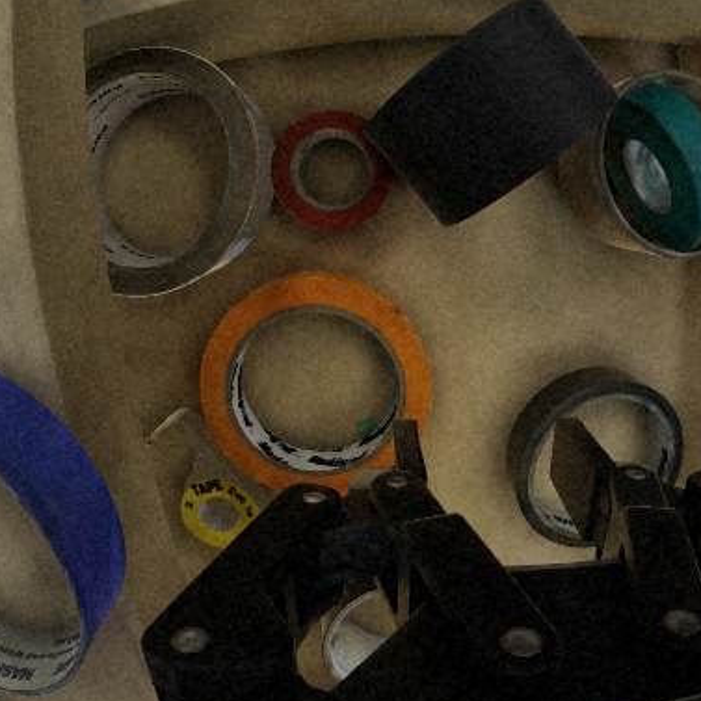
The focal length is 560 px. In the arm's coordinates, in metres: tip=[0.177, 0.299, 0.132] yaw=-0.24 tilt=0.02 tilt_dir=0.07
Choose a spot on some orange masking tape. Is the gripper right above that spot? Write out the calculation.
Orange masking tape: pixel (376, 317)
Going straight down, the gripper lands at: (444, 357)
Gap right in the picture ~ -0.033 m
Gap up in the picture ~ 0.026 m
Picture right, in the arm's axes = (cos(yaw), sin(yaw)) = (cos(-0.24), sin(-0.24)) = (0.971, -0.238)
Picture up, in the arm's axes = (-sin(yaw), cos(yaw)) = (0.238, 0.971)
Move = gap right * picture right + gap up * picture up = -0.033 * (0.971, -0.238) + 0.026 * (0.238, 0.971) = (-0.026, 0.033) m
Target = tip + move = (0.177, 0.299) + (-0.026, 0.033) = (0.151, 0.332) m
Length of the move = sqrt((-0.026)**2 + 0.033**2) = 0.042 m
Lined up (within 0.02 m)? 0.042 >= 0.02, so no
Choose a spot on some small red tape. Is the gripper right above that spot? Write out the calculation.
Small red tape: pixel (292, 190)
Going straight down, the gripper lands at: (444, 357)
Gap right in the picture ~ -0.068 m
Gap up in the picture ~ 0.080 m
Picture right, in the arm's axes = (cos(yaw), sin(yaw)) = (cos(-0.24), sin(-0.24)) = (0.971, -0.238)
Picture up, in the arm's axes = (-sin(yaw), cos(yaw)) = (0.238, 0.971)
Move = gap right * picture right + gap up * picture up = -0.068 * (0.971, -0.238) + 0.080 * (0.238, 0.971) = (-0.047, 0.094) m
Target = tip + move = (0.177, 0.299) + (-0.047, 0.094) = (0.130, 0.393) m
Length of the move = sqrt((-0.047)**2 + 0.094**2) = 0.105 m
Lined up (within 0.02 m)? 0.105 >= 0.02, so no
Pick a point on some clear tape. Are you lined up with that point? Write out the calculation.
Clear tape: pixel (142, 67)
Going straight down, the gripper lands at: (444, 357)
Gap right in the picture ~ -0.125 m
Gap up in the picture ~ 0.134 m
Picture right, in the arm's axes = (cos(yaw), sin(yaw)) = (cos(-0.24), sin(-0.24)) = (0.971, -0.238)
Picture up, in the arm's axes = (-sin(yaw), cos(yaw)) = (0.238, 0.971)
Move = gap right * picture right + gap up * picture up = -0.125 * (0.971, -0.238) + 0.134 * (0.238, 0.971) = (-0.089, 0.160) m
Target = tip + move = (0.177, 0.299) + (-0.089, 0.160) = (0.088, 0.459) m
Length of the move = sqrt((-0.089)**2 + 0.160**2) = 0.183 m
Lined up (within 0.02 m)? 0.183 >= 0.02, so no
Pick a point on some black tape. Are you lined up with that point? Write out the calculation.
Black tape: pixel (458, 116)
Going straight down, the gripper lands at: (444, 357)
Gap right in the picture ~ -0.007 m, after correcting for the viewing angle (in raw pixels, the point is right of the landing spot)
Gap up in the picture ~ 0.102 m
Picture right, in the arm's axes = (cos(yaw), sin(yaw)) = (cos(-0.24), sin(-0.24)) = (0.971, -0.238)
Picture up, in the arm's axes = (-sin(yaw), cos(yaw)) = (0.238, 0.971)
Move = gap right * picture right + gap up * picture up = -0.007 * (0.971, -0.238) + 0.102 * (0.238, 0.971) = (0.017, 0.101) m
Target = tip + move = (0.177, 0.299) + (0.017, 0.101) = (0.194, 0.400) m
Length of the move = sqrt(0.017**2 + 0.101**2) = 0.102 m
Lined up (within 0.02 m)? 0.102 >= 0.02, so no
